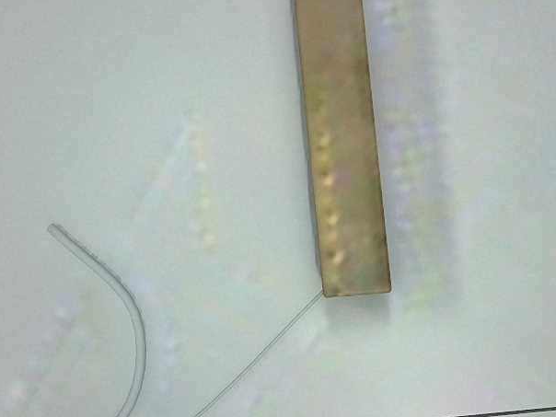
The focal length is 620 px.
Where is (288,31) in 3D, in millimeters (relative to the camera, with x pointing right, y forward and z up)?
(5, 304, 86)

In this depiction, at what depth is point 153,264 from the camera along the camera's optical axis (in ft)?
1.015

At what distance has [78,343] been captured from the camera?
1.025ft

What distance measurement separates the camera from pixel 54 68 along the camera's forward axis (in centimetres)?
31.6

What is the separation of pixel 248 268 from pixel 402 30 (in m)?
0.136

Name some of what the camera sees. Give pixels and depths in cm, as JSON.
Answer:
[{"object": "wooden bar", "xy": [353, 259], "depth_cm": 27.2}]

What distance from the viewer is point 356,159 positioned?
27.3cm

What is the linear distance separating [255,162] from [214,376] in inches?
4.18

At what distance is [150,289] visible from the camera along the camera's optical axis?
30.9 cm

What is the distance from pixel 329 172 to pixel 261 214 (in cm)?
4.7

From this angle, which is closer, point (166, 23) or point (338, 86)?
point (338, 86)

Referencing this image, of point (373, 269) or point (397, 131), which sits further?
point (397, 131)

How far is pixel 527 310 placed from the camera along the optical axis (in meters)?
0.291

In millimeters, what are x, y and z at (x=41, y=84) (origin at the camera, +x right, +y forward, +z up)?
(-120, 317, 63)

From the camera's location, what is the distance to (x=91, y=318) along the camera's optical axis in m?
0.312

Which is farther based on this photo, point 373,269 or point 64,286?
point 64,286

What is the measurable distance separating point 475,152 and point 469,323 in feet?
0.264

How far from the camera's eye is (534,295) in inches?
11.45
